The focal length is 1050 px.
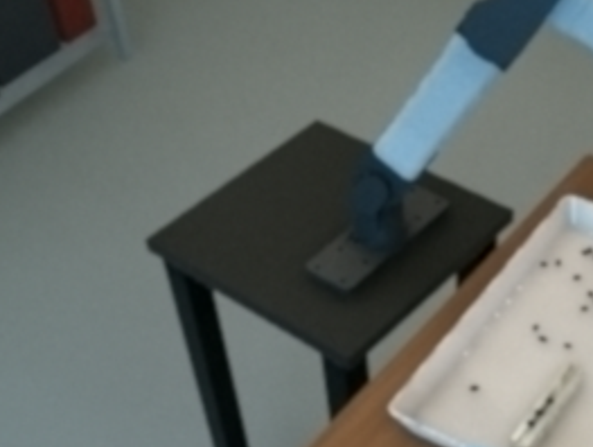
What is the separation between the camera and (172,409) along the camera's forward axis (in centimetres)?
207.1

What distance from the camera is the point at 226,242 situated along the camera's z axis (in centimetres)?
131.3

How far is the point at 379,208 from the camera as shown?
3.946 feet

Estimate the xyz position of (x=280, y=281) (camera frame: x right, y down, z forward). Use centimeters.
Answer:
(-1.8, 6.9, 124.9)

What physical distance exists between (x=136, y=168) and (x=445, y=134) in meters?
1.690

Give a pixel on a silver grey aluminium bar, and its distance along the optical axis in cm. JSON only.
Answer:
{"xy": [560, 382], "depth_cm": 104.8}

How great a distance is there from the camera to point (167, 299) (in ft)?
7.601

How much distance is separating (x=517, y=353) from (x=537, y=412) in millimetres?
108

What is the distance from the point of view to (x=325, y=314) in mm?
1198

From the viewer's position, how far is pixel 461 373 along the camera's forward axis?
1.091m

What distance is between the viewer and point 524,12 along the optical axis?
0.934m

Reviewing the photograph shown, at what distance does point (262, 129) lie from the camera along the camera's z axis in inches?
109.08

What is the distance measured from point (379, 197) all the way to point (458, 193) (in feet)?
0.664

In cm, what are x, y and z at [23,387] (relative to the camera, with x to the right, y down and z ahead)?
(-54.9, 33.3, 216.1)
